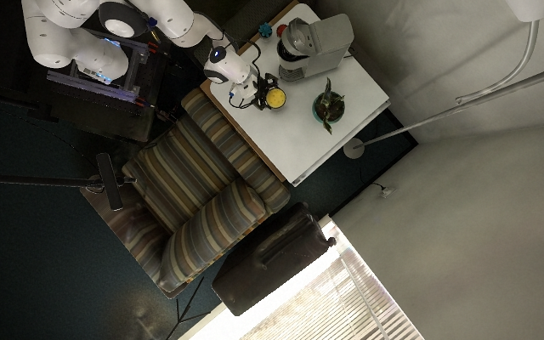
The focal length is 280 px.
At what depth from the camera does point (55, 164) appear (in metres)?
2.085

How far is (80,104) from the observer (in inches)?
51.70

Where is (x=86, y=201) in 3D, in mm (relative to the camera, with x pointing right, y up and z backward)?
(-1367, -228, -2081)

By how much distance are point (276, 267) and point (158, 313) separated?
1.144 m

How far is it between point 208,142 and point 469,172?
1220mm

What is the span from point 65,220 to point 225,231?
1568 millimetres

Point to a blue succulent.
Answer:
(268, 35)

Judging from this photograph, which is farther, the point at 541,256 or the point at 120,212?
the point at 120,212

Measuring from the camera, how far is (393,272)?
2.880ft

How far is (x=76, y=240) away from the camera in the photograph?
2093 mm

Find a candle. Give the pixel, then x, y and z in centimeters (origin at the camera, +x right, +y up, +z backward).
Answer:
[272, 98], at (0.2, 31.1, -122.2)

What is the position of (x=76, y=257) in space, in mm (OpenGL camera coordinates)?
(-1453, -652, -2096)

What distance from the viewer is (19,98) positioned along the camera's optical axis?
52.25 inches

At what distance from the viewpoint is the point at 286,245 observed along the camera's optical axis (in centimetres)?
152.2

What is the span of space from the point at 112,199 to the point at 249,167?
26.00 inches

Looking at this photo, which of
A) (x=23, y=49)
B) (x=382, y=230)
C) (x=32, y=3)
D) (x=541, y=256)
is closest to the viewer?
(x=541, y=256)

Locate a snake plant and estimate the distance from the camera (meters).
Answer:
(323,104), 1.215 meters

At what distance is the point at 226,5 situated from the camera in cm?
154.8

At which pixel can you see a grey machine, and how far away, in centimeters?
(328, 49), 101.1 centimeters

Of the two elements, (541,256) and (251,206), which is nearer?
(541,256)

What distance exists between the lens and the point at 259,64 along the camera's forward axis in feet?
4.316
